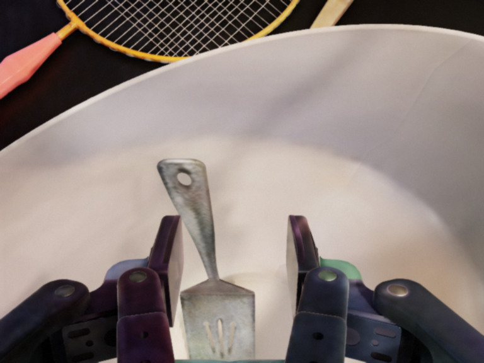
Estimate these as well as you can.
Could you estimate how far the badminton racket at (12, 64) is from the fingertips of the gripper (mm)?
About 403 mm

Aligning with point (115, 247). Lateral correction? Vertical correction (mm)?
65 mm to the left / 47 mm down

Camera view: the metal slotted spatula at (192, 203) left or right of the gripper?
Left

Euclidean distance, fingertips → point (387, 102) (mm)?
About 79 mm

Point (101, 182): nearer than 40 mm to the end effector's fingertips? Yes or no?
No

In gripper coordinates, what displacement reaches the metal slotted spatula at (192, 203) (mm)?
22 mm to the left / 16 mm down / 60 mm forward

